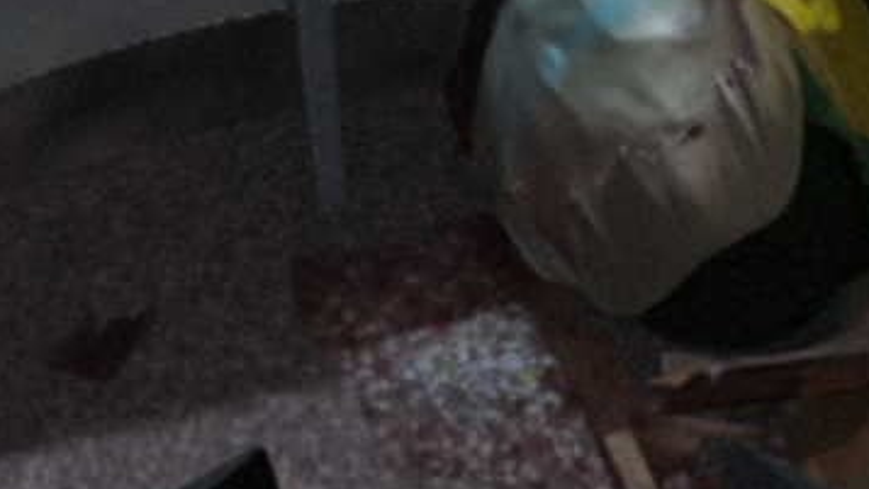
how far do my fingers have to go to hit the grey plastic bag at (643, 57), each way
Reply in plain English.
=> Approximately 4.3 inches to the right, 3.2 inches up and 12.6 inches forward.
you're the gripper. is the spot at (651, 205) less than 6.8 inches from your fingertips?
=> no
